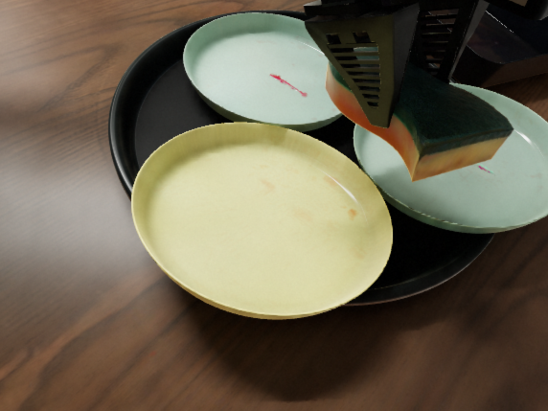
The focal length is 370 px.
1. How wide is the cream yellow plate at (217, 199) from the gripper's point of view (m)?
About 0.183m
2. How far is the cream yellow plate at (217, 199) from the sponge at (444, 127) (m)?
About 0.162m
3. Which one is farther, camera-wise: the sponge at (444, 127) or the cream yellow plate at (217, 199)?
The cream yellow plate
